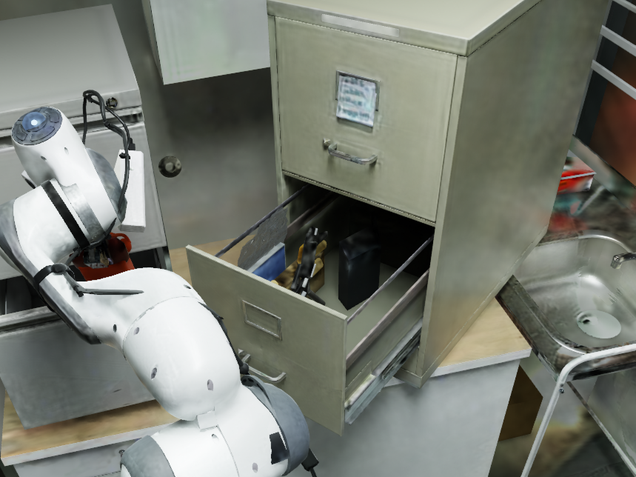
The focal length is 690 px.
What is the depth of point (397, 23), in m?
1.076
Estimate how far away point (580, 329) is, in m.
1.855
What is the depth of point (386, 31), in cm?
108.8
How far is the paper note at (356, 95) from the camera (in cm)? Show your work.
Actual span ~ 7.4 cm
Opposite edges: (353, 122), (358, 79)
Span in the image = sqrt((358 - 353)**2 + (122 - 79)**2) = 43 px
Distance = focal length * actual span / span in the image = 690 * 7.4 / 43 = 118.7 cm
